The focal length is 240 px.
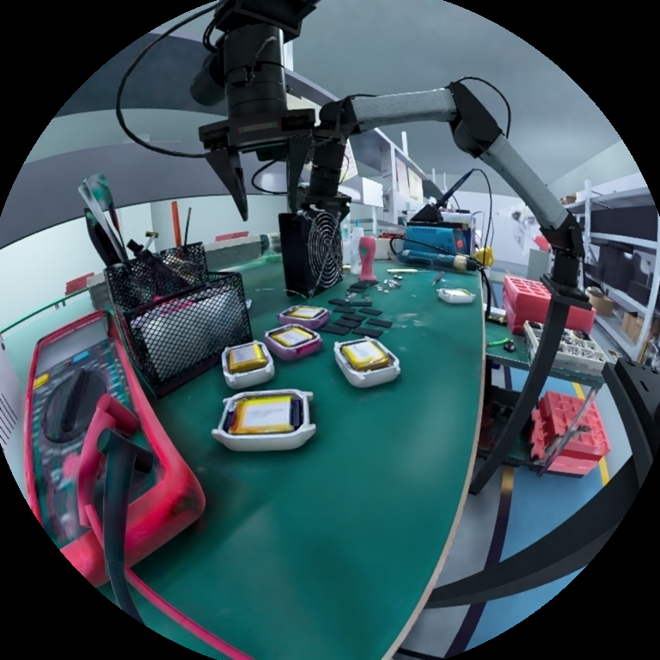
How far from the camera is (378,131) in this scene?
54.1 centimetres

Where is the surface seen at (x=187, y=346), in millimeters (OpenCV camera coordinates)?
(-104, 12, 154)

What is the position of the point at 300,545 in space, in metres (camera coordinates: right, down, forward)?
(-0.011, 0.078, 0.062)

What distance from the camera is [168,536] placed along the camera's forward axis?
49 millimetres

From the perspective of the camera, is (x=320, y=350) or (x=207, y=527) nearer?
(x=207, y=527)

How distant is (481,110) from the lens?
8.63 inches

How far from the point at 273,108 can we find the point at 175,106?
0.37 meters

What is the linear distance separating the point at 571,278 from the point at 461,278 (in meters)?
0.25

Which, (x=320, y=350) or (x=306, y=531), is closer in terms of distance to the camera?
(x=306, y=531)

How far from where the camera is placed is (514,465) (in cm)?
67.3

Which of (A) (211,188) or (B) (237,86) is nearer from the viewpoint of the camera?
(B) (237,86)

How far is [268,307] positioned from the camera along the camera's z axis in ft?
1.01

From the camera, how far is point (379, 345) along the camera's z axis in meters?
0.17

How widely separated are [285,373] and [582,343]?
935 millimetres

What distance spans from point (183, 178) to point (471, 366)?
0.80 metres

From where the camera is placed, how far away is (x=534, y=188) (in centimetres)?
26.3

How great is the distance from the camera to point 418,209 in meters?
0.87

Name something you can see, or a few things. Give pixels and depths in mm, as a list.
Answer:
- white watch case (278, 421): 108 mm
- red multimeter (105, 416): 52 mm
- black fan (317, 258): 321 mm
- beige parts tray (567, 355): 433 mm
- pink foam tray (528, 294): 636 mm
- open watch case (282, 341): 186 mm
